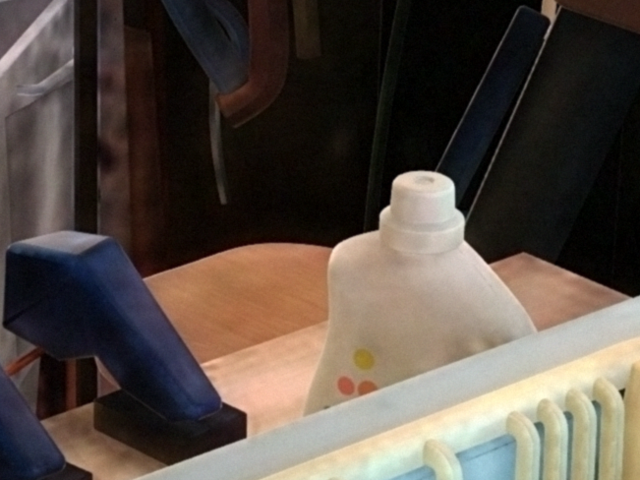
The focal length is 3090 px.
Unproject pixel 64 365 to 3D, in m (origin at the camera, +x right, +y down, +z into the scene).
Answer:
(-0.067, 0.033, 0.808)

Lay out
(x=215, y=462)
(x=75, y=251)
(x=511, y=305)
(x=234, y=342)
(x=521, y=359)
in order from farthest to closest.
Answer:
(x=234, y=342) → (x=75, y=251) → (x=511, y=305) → (x=521, y=359) → (x=215, y=462)

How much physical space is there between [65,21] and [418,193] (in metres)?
1.739

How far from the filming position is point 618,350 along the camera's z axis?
631 mm

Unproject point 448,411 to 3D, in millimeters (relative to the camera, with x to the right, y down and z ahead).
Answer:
(25, 33, 603)

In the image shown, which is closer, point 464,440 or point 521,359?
point 464,440

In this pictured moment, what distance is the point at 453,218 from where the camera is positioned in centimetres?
70.2

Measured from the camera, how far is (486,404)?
1.990ft

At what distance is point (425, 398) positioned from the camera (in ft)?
2.051

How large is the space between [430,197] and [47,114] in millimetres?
1706

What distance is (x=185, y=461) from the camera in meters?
0.596

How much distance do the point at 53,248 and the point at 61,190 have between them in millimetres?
1657

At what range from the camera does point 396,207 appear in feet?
2.297

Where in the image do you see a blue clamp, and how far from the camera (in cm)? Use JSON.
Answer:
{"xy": [168, 386], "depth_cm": 77.0}

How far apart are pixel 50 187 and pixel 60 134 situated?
1.78 inches

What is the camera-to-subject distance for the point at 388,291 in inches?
27.68

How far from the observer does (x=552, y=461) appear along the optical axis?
613mm
